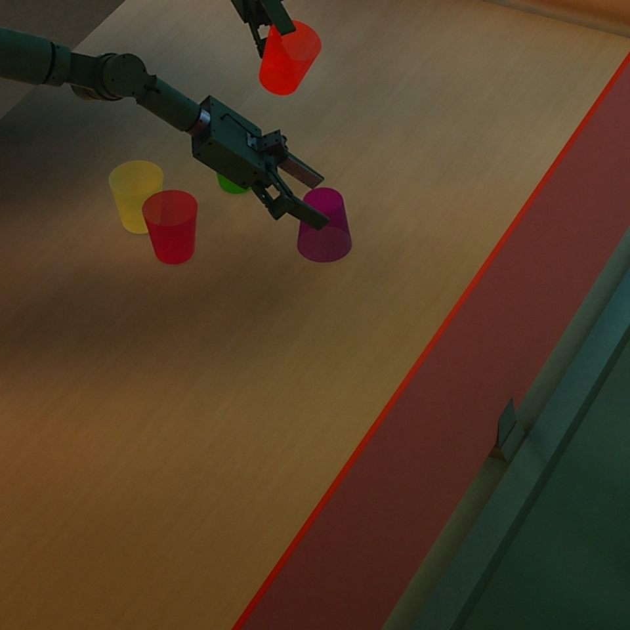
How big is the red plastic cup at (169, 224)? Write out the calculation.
Physical size ≈ 10.4 cm
Opposite edges: (169, 189), (169, 264)
Size in pixels = 264 − 189 = 75 px
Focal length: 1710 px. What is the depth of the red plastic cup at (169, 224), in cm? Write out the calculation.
Distance = focal length × physical size ÷ size in pixels = 1710 × 10.4 ÷ 75 = 237.1 cm
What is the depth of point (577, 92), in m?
2.61
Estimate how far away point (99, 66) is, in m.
2.19
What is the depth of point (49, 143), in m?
2.62
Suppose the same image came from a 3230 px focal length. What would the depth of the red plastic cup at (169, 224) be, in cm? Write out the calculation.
Distance = focal length × physical size ÷ size in pixels = 3230 × 10.4 ÷ 75 = 447.9 cm
